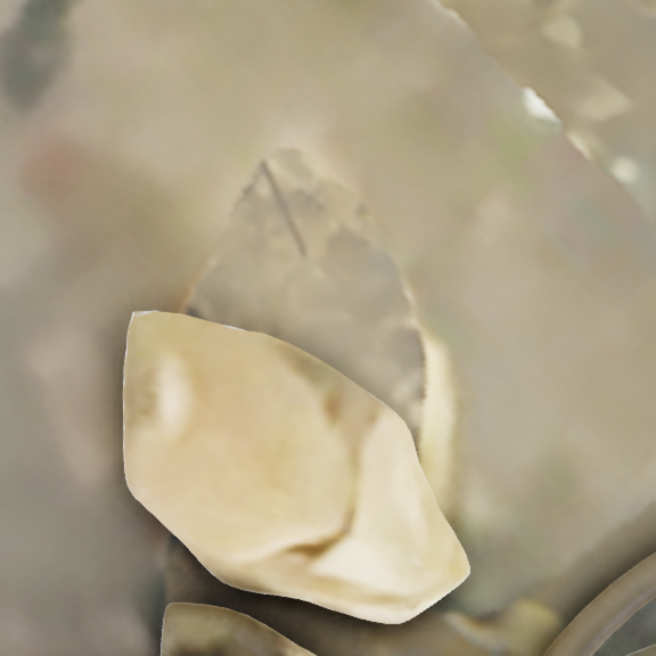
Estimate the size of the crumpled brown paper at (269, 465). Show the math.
Actual size: about 6.1 cm
Opposite edges: (123, 430), (438, 506)
Size in the image = sqrt((438 - 123)^2 + (506 - 430)^2) = 324 px
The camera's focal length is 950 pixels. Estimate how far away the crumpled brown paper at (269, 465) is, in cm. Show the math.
Depth = focal length * actual size / size in the image = 950 * 6.1 / 324 = 17.9 cm
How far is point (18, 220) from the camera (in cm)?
21.8
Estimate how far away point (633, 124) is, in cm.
21.5
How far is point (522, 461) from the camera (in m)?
0.19
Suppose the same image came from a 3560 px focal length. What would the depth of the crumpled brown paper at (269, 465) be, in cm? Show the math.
Depth = focal length * actual size / size in the image = 3560 * 6.1 / 324 = 67.0 cm
